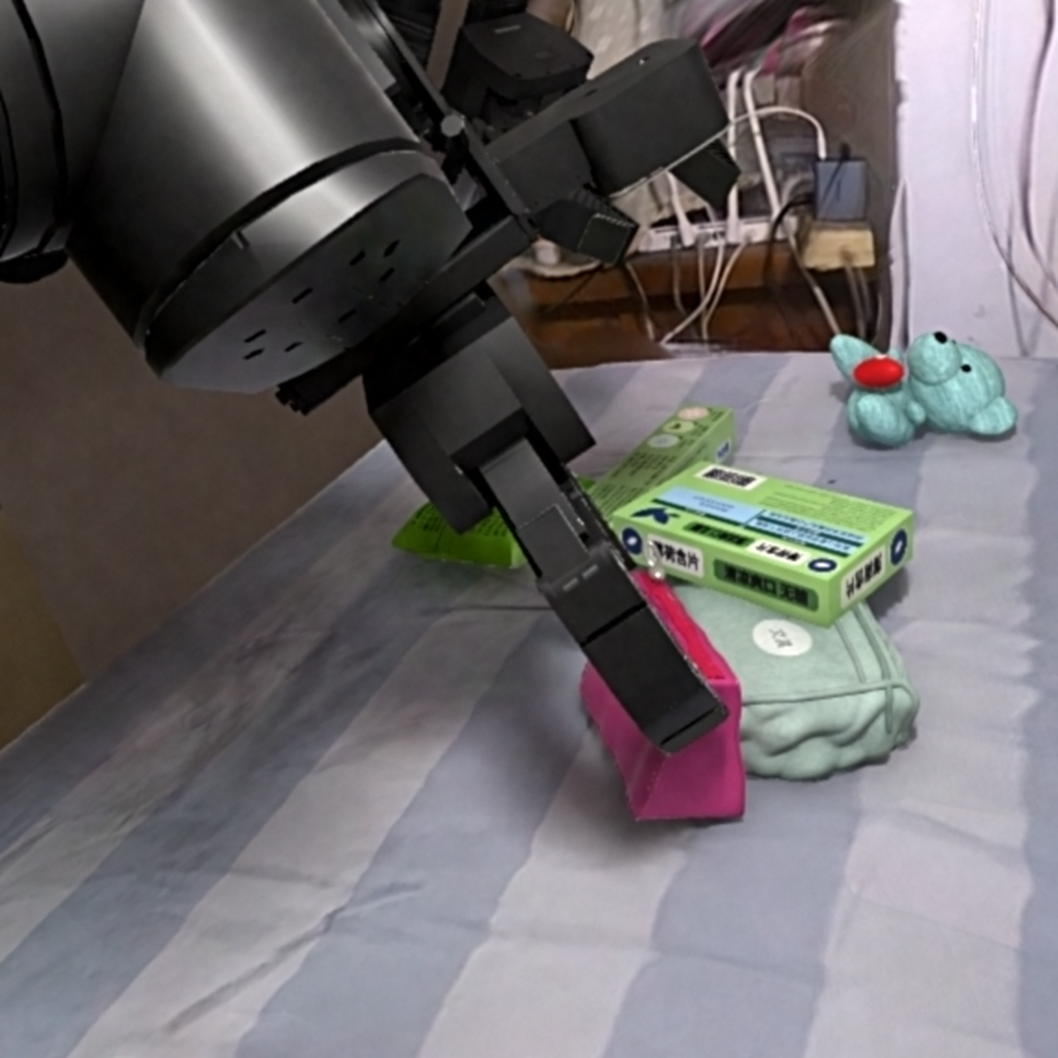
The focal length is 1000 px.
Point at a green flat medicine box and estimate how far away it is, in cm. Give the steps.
Location: (812, 552)
Edges: (619, 509), (892, 575)
Apparent size = √((892 - 619)² + (575 - 509)²) = 281 px
Real size ≈ 13.3 cm
Distance from the camera = focal length · real size / apparent size = 1000 · 13.3 / 281 = 47.3 cm
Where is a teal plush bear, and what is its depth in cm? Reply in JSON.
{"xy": [943, 385], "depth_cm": 62.2}
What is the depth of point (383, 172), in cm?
19.6
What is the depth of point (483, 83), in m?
0.55
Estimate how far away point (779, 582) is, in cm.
44.2
